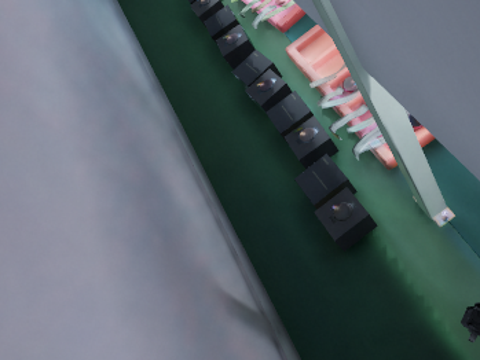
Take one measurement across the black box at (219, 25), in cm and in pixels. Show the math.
True size ≈ 9.6 cm
Endpoints: (209, 33), (234, 15)
Size in the image = √((234 − 209)² + (33 − 15)²) = 31 px
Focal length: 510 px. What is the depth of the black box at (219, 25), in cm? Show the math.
Distance from the camera = focal length × true size ÷ size in the image = 510 × 9.6 ÷ 31 = 157.9 cm
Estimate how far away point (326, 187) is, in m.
1.123
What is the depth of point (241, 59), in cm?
154.7
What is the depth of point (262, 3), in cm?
160.1
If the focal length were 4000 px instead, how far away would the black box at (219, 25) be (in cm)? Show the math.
Distance from the camera = focal length × true size ÷ size in the image = 4000 × 9.6 ÷ 31 = 1238.7 cm
